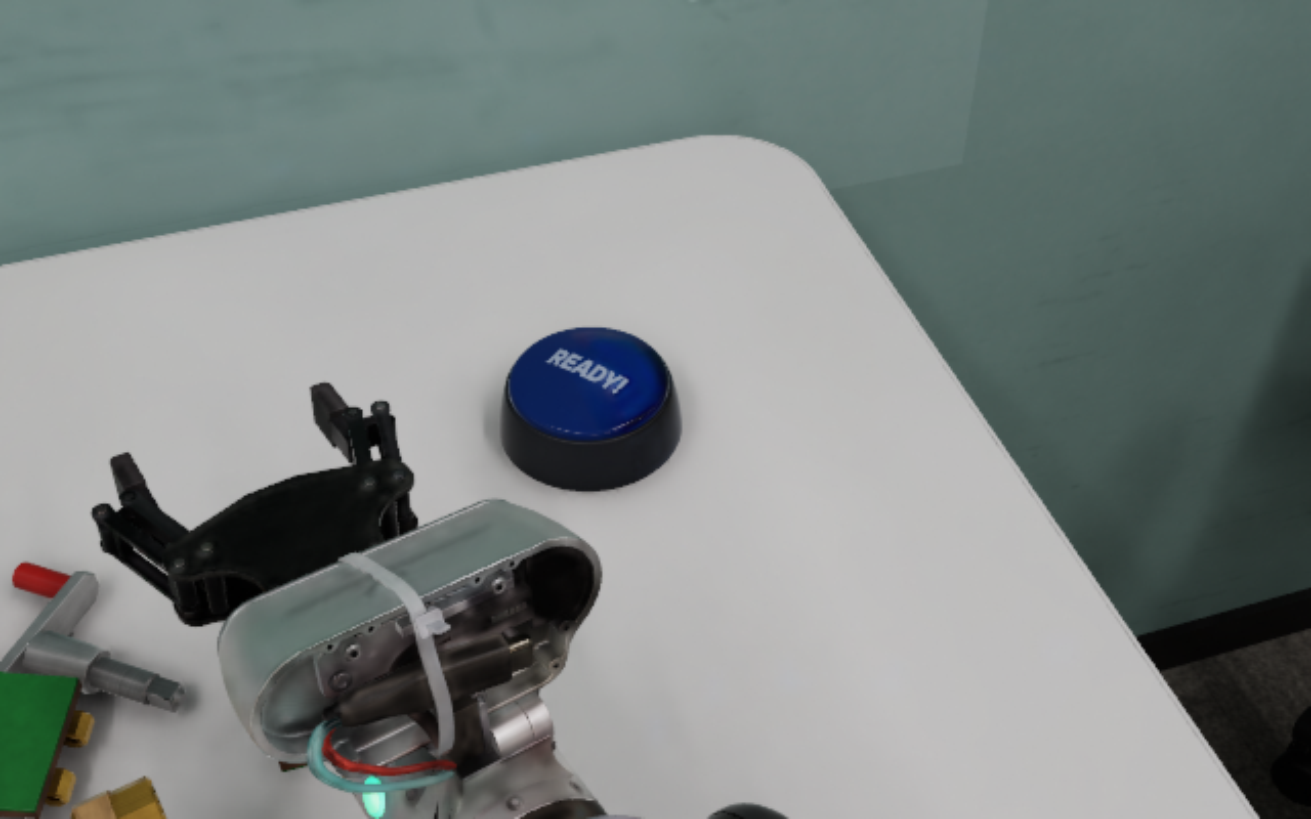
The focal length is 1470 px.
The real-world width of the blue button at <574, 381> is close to 8.4 centimetres.
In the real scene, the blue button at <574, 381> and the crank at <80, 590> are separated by 23.2 centimetres, point to point.
